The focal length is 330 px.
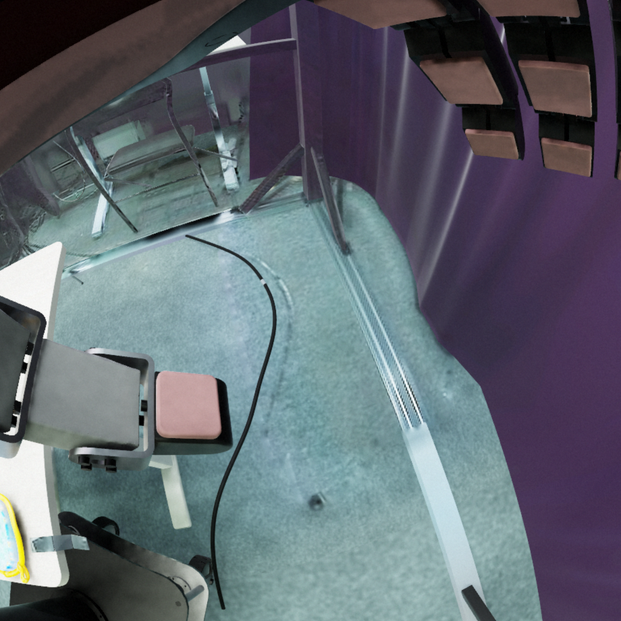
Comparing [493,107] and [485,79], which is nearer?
[485,79]

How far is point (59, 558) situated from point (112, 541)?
0.548 meters

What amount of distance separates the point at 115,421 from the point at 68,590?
88.2 cm

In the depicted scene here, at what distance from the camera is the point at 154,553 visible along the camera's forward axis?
0.629 meters

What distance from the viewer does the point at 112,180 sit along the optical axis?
124.1 cm

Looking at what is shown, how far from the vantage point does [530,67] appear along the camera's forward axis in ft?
0.220

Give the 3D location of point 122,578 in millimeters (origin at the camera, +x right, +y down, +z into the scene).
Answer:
(-410, 596, 480)

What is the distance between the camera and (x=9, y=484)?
0.284 metres

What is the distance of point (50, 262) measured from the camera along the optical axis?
487mm

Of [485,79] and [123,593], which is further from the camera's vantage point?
[123,593]

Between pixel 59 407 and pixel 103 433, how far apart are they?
15 millimetres

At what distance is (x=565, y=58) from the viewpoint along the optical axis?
5.6 cm

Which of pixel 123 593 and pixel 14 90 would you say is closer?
pixel 14 90

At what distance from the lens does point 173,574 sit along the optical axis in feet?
1.982

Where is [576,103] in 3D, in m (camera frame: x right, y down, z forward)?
(0.091, -0.070, 0.072)

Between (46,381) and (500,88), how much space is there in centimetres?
17.6

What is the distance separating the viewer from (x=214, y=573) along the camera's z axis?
736mm

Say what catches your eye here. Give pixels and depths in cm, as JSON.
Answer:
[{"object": "folding chair", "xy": [142, 151], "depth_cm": 122.2}, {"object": "oval teal sponge", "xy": [7, 551], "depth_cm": 21.2}]
